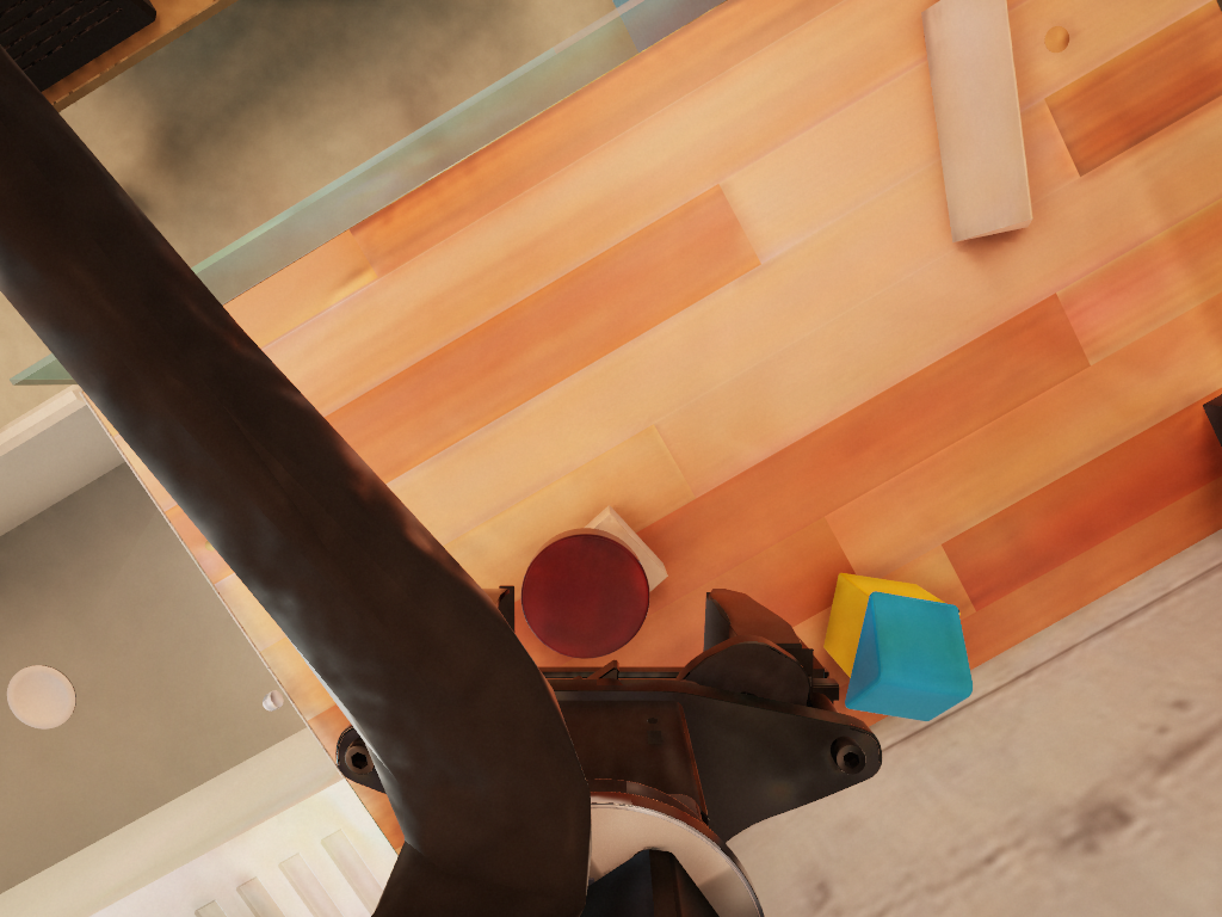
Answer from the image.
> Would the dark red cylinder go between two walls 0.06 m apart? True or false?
True.
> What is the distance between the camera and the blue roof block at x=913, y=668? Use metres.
0.190
